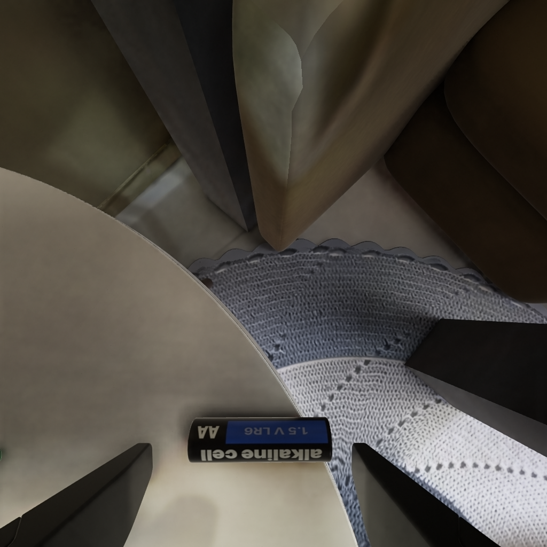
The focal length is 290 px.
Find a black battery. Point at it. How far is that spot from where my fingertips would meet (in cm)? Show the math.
Where the fingertips would meet: pixel (252, 458), depth ≈ 9.3 cm
Black battery: pixel (235, 448), depth ≈ 9.7 cm
Ahead = object depth - fingertip depth = 9.7 - 9.3 = 0.4 cm
Right of the fingertips ≈ -0.6 cm
Down from the fingertips ≈ 0.0 cm
Distance = √(ahead² + right² + down²) = √(0.4² + (-0.6)² + 0.0²) = 0.7 cm
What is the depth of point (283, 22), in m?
0.156
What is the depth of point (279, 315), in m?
0.685
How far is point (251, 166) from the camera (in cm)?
34.0
